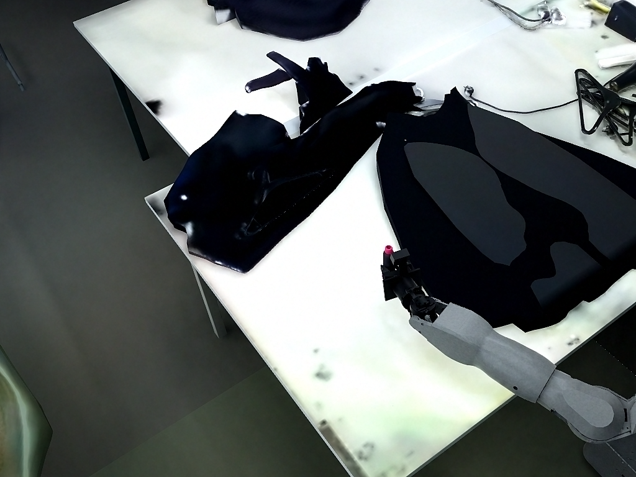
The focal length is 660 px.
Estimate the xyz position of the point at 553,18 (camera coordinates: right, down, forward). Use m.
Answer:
(0.939, -0.875, 2.639)

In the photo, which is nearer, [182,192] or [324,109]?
[182,192]

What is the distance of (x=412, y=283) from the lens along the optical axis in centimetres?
164.9

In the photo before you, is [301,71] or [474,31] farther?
[474,31]

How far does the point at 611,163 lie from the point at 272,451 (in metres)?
1.526

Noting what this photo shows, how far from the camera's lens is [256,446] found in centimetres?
242.7

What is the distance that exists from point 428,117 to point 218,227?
777mm

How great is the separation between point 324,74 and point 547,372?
4.643 ft

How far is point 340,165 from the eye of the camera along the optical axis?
2176 mm

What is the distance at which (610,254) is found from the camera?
1.860m

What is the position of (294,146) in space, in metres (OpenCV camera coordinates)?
(-0.078, -0.302, 2.169)

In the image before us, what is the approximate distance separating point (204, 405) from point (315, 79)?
1299 millimetres

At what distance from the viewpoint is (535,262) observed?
1833 mm

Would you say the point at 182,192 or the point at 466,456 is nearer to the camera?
the point at 182,192

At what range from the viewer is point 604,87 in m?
2.335

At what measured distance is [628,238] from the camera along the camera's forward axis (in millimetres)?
1892

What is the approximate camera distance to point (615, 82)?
2.337 metres
